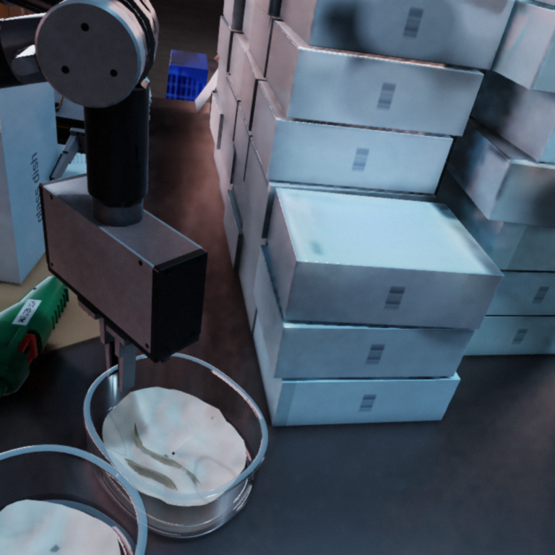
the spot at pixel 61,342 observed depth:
58.2 cm
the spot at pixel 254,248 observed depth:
64.0 cm
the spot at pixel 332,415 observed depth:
54.4 cm
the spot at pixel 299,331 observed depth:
47.2 cm
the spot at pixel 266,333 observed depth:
53.4 cm
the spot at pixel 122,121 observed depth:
34.6 cm
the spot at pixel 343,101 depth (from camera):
51.5 cm
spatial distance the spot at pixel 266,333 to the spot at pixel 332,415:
10.8 cm
